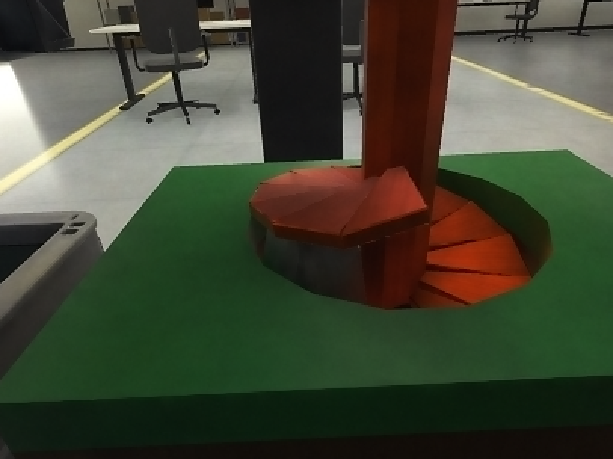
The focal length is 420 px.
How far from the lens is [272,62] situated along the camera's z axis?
0.696 meters

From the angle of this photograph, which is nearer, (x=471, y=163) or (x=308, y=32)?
(x=471, y=163)

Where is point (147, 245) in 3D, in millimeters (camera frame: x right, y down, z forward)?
(-34, 3, 90)

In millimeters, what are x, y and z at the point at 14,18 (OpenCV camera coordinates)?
(-197, -142, 288)

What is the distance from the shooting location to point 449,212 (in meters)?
0.109

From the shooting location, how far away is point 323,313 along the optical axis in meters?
0.068

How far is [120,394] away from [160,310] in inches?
0.66

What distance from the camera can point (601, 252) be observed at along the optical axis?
78 mm

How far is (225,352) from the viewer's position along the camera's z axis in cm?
6.2

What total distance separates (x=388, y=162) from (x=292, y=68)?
0.674 metres

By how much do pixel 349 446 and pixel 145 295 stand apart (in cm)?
4.2

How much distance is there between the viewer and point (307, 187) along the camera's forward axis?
9.3 centimetres

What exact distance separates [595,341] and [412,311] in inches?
1.02

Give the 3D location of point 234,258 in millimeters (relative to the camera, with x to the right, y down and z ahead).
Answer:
(-14, 6, 84)

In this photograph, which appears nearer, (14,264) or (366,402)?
(366,402)

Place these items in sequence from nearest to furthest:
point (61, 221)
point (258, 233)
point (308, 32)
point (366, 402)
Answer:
1. point (366, 402)
2. point (258, 233)
3. point (61, 221)
4. point (308, 32)

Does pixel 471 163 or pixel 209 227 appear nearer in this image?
pixel 209 227

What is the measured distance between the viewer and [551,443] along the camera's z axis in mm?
61

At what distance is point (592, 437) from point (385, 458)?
3.0 cm

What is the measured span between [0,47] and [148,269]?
305 millimetres

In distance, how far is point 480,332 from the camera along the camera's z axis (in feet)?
0.203

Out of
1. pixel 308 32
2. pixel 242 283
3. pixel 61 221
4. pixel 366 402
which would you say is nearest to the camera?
pixel 366 402

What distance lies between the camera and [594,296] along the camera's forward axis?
67mm
